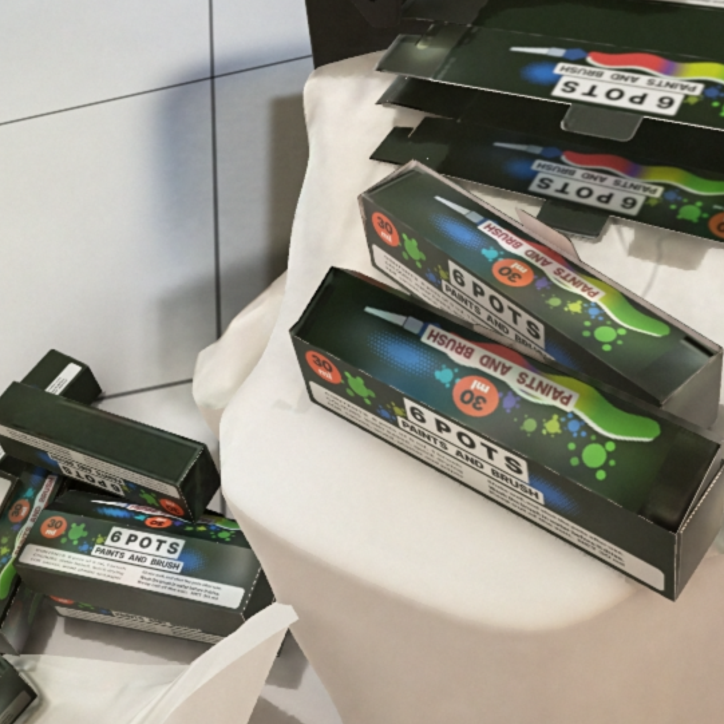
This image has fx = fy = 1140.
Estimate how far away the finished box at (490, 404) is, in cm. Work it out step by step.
Real span ~ 16.5 cm
Opposite edges: (307, 303), (718, 531)
Span in the image = sqrt((718 - 307)**2 + (531 - 303)**2) = 470 px
Depth = focal length * real span / span in the image = 1140 * 16.5 / 470 = 40.0 cm
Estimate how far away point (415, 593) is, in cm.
40.0
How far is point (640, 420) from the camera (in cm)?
36.5
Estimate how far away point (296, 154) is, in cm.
106.2
